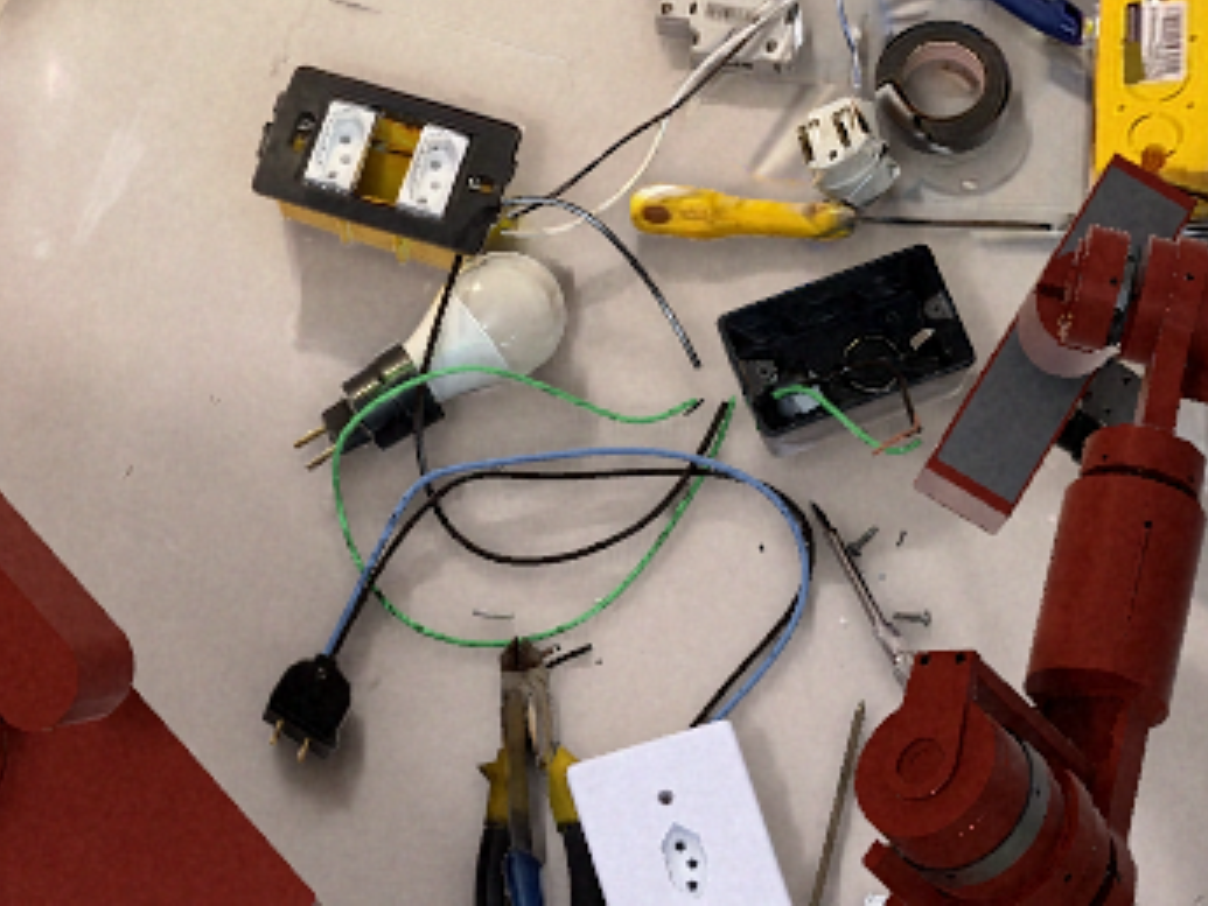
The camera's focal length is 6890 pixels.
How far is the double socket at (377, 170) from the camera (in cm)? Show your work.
Real size ≈ 12.0 cm
Opposite edges: (263, 138), (503, 206)
Size in pixels = √((503 - 263)² + (206 - 138)²) = 249 px
Distance from the camera = focal length × real size / size in pixels = 6890 × 12.0 / 249 = 332.0 cm
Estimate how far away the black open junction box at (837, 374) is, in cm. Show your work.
Real size ≈ 11.3 cm
Opposite edges: (749, 406), (966, 328)
Size in pixels = √((966 - 749)² + (406 - 328)²) = 231 px
Distance from the camera = focal length × real size / size in pixels = 6890 × 11.3 / 231 = 337.0 cm
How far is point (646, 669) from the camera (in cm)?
321.9
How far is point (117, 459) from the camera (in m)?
3.275
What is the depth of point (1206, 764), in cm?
318.5
